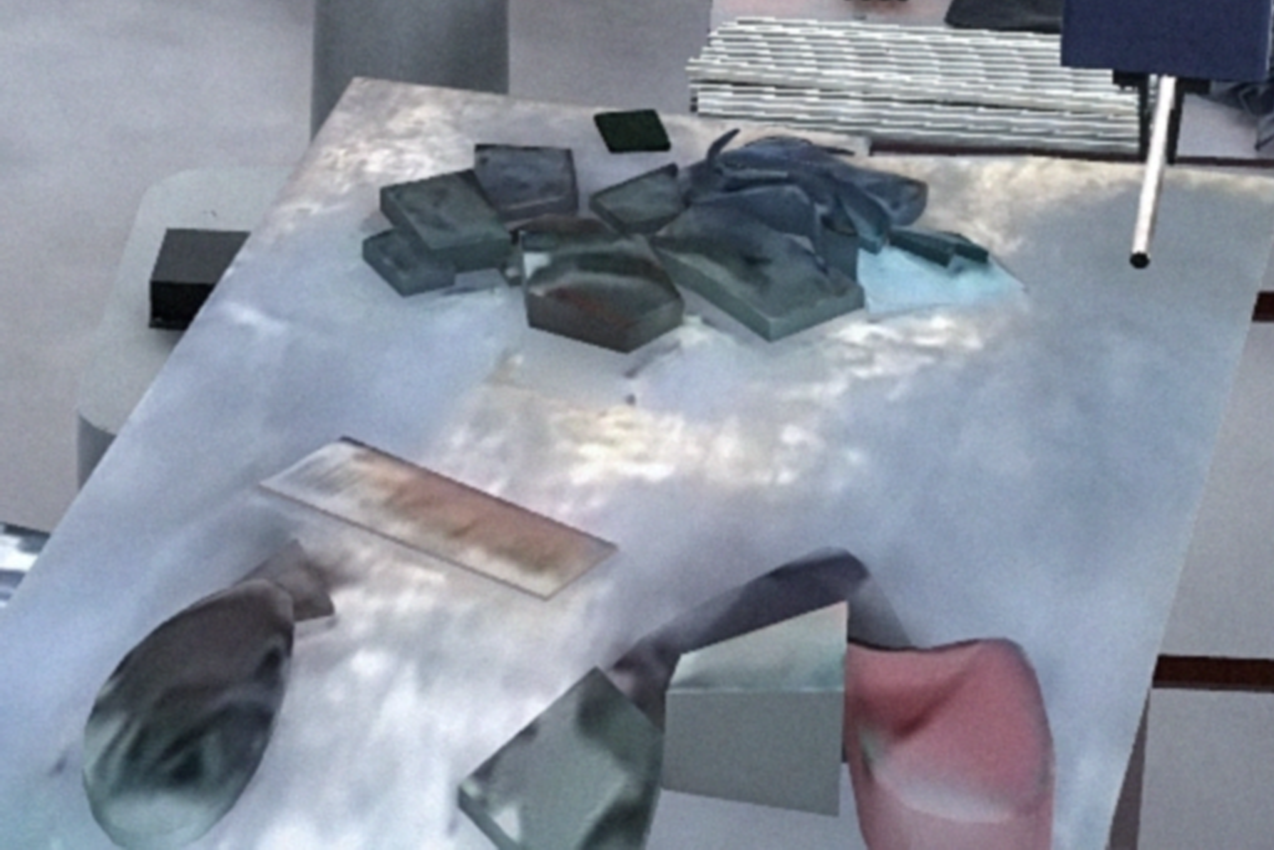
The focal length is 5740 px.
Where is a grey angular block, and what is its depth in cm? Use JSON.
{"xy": [763, 729], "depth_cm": 348.9}
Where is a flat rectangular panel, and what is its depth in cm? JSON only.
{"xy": [358, 483], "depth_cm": 386.5}
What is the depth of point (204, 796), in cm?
347.3
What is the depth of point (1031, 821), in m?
3.41
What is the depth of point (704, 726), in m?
3.50
